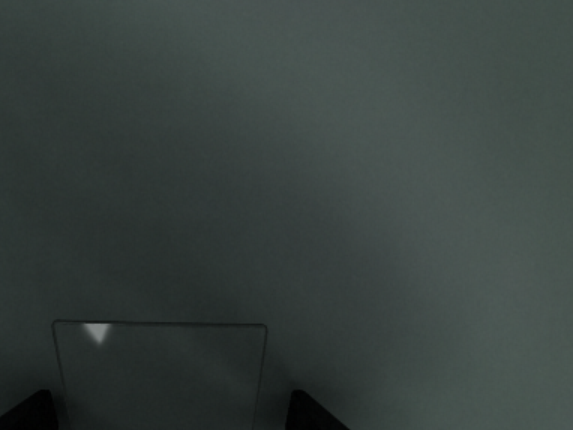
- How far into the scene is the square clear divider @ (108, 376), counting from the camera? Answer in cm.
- 9.5 cm
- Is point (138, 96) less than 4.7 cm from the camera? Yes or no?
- No
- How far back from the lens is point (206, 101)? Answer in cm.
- 8.2 cm
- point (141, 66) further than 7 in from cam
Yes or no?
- No
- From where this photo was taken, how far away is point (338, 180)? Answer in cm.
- 9.2 cm
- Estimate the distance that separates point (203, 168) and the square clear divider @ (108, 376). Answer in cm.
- 5.5 cm
